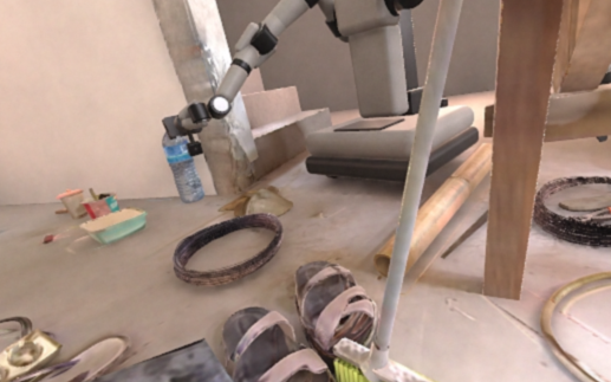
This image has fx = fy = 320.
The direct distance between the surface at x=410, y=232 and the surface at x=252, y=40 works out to 97.7cm.
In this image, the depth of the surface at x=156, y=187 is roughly 152.9cm.
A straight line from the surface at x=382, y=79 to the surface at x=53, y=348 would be 100.2cm long.
